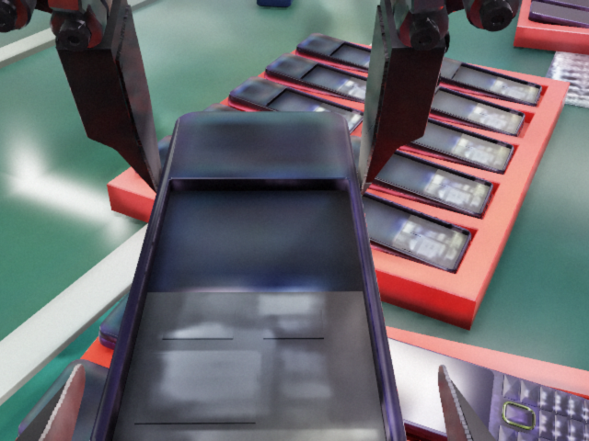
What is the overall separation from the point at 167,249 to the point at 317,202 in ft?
0.134

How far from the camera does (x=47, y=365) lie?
1.310 feet

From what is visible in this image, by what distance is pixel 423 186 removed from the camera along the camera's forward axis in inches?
20.30

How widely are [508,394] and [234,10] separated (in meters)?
0.764

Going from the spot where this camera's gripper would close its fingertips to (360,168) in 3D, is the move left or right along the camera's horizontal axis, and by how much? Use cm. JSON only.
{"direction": "right", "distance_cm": 2.4}

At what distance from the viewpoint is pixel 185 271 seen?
147 mm

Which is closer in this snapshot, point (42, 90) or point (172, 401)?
point (172, 401)

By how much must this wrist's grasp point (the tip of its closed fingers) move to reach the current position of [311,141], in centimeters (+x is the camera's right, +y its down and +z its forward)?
(1.1, -5.1, 5.8)

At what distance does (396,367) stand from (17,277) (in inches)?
11.14

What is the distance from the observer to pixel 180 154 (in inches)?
7.14

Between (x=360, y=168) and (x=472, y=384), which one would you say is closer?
(x=360, y=168)

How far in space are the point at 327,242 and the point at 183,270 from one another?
3.5cm

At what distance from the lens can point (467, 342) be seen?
418 millimetres

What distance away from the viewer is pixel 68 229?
0.519 metres

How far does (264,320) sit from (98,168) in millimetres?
496

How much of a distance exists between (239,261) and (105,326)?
0.243 metres

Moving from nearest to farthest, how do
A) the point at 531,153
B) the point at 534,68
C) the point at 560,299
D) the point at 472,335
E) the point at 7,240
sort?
the point at 472,335 → the point at 560,299 → the point at 7,240 → the point at 531,153 → the point at 534,68

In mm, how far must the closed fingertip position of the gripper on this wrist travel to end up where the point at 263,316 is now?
11

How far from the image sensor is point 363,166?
0.171 m

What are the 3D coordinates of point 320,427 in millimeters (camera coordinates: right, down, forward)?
(5, 36, 114)

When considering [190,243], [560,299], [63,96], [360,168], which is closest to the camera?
[190,243]

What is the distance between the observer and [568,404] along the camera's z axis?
13.46 inches

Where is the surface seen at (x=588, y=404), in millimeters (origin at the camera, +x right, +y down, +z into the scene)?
(153, 96, 343)

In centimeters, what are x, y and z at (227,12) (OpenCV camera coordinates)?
(-9.7, -30.4, 95.6)

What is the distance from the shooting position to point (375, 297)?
13.5 centimetres

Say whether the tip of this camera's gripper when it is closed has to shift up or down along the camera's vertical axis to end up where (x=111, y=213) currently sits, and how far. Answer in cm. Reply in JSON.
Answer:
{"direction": "up", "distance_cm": 3.5}

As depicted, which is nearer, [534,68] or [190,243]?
[190,243]
